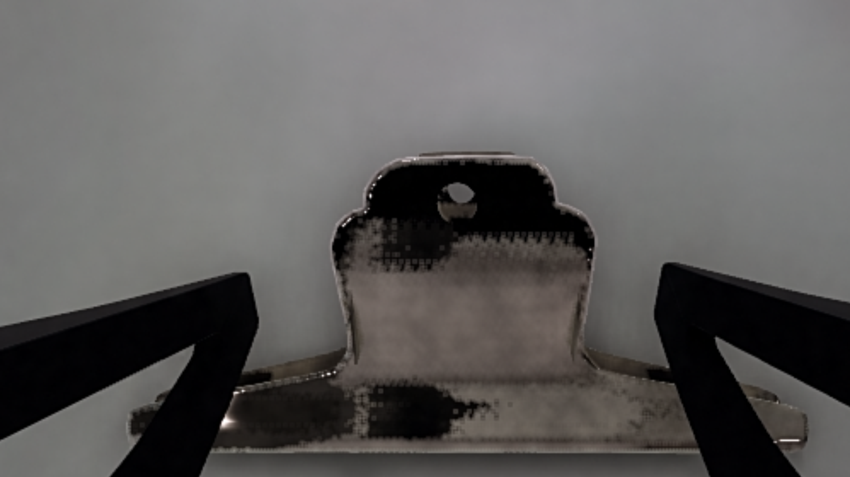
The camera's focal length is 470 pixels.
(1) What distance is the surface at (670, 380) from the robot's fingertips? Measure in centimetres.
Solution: Straight-line range from the fingertips to the surface at (670, 380): 7.3cm.
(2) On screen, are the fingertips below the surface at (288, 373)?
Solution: No.
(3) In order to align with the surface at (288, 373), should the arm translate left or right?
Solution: Measured against the claw, the surface at (288, 373) lies left.
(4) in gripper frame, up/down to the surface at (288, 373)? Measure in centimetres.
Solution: In the gripper frame, the vertical correction needed to align with the surface at (288, 373) is 3.7cm down.
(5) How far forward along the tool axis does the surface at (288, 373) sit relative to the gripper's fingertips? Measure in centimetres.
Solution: The approach-axis offset between the TCP and the surface at (288, 373) is 1.6cm.
